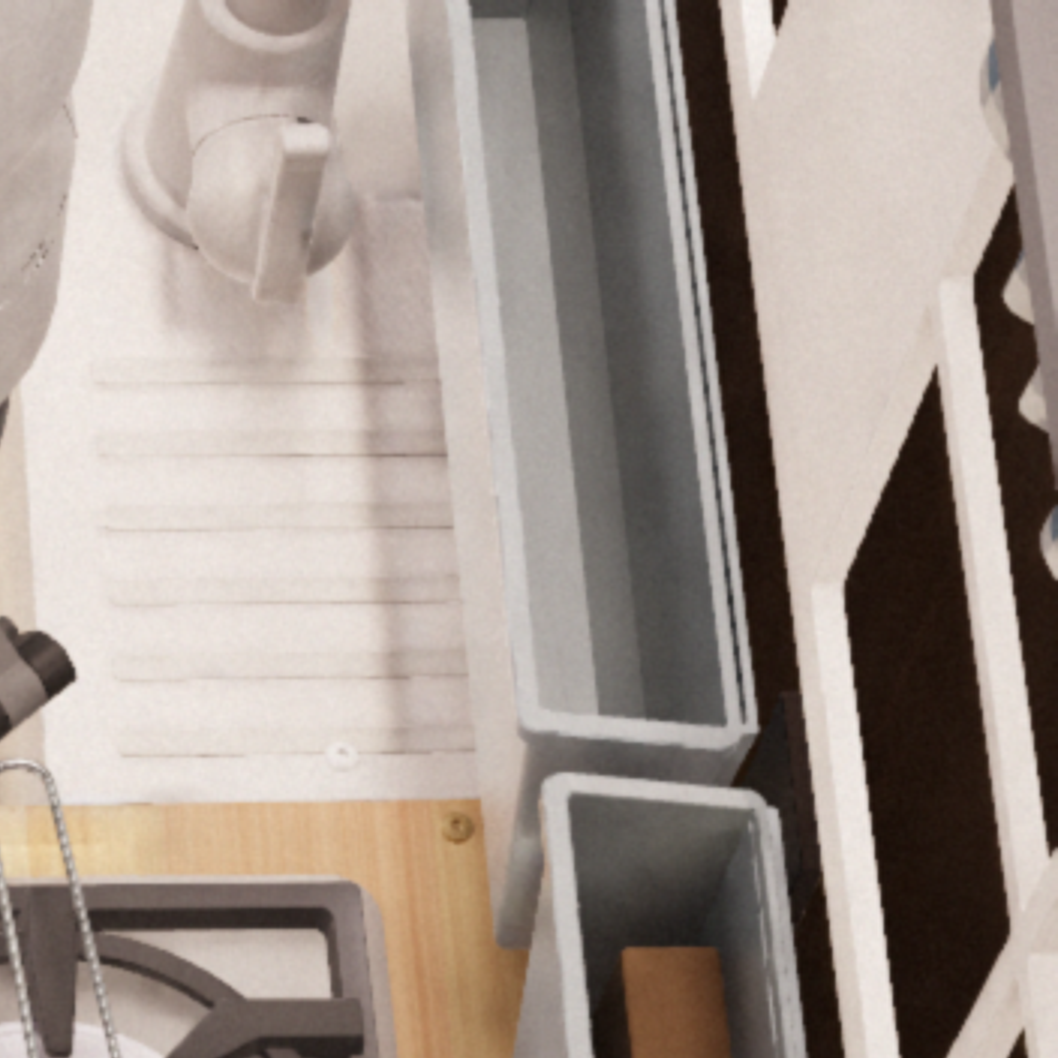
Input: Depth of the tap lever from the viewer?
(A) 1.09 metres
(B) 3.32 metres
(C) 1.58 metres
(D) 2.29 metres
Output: (C) 1.58 metres
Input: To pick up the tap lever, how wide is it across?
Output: 0.04 metres
